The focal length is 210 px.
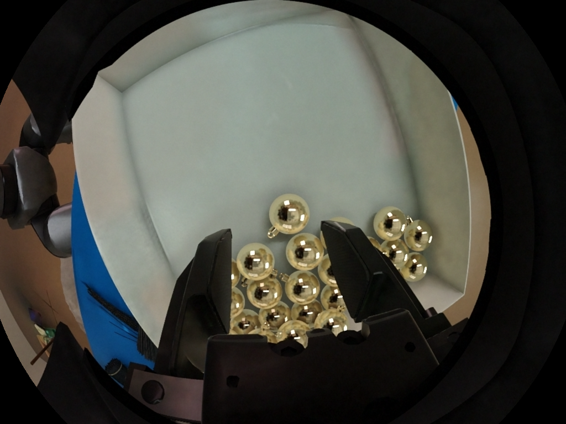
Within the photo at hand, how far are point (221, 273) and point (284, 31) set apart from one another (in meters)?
0.20

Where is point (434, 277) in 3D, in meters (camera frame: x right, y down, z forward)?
(0.170, 0.074, 0.182)

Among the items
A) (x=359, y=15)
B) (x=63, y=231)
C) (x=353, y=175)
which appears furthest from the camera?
(x=63, y=231)

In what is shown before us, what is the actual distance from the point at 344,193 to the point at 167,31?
0.21m

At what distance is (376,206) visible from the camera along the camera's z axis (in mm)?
183

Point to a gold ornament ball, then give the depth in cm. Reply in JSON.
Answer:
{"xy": [294, 211], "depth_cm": 14.7}

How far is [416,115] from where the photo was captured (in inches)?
5.54

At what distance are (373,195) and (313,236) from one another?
7.0 centimetres

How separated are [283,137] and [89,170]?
15.7 centimetres

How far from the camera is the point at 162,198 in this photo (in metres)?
0.17

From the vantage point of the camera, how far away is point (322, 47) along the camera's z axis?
0.477 ft

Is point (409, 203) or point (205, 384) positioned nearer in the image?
point (205, 384)

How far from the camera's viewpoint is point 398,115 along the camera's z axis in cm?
16.1

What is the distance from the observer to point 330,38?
14.3cm

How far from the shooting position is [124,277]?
119 millimetres

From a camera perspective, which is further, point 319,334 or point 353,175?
point 353,175

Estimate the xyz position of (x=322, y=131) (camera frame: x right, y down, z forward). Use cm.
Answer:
(3.3, -6.7, 16.4)

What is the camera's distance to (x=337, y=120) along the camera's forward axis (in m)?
0.16
